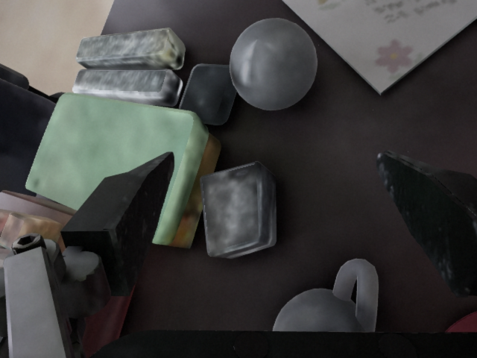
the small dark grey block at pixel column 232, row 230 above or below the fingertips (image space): Below.
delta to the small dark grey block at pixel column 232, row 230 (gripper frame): 1.8cm to the left / 6.0cm down / 3.1cm forward.
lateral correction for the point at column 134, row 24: 12.2cm to the left.
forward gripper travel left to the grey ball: 7.2cm.
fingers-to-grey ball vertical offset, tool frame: 2.4cm up.
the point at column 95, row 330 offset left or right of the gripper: 10.8cm to the left.
